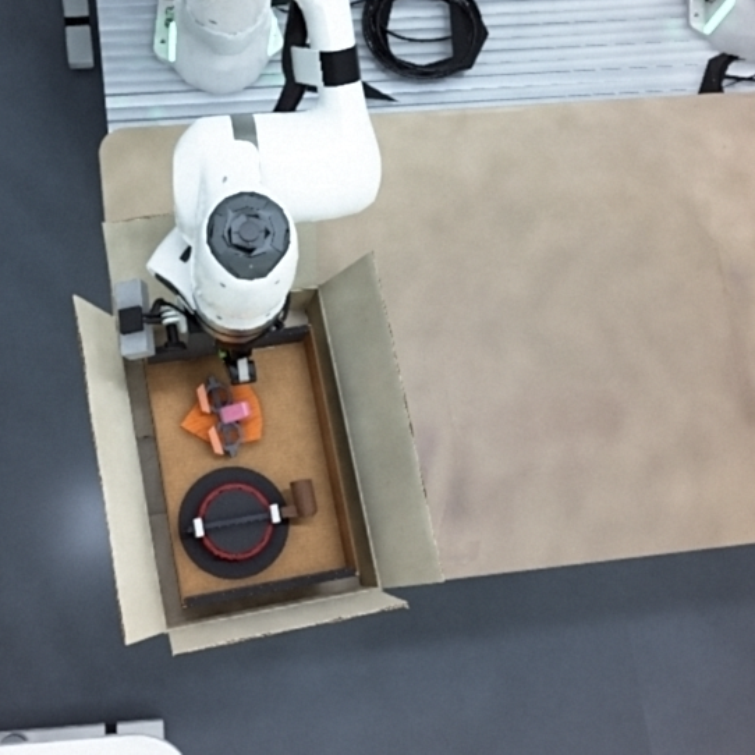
What's the range from the camera to the pipe @ (304,493), in centimeters?
Answer:
about 109.2 centimetres
Across, is the hat @ (243,495) bigger than 20 centimetres? Yes or no?
Answer:
no
In this picture, how far from the camera is the hat @ (243,495), in centimeters?
Answer:
about 109.9 centimetres
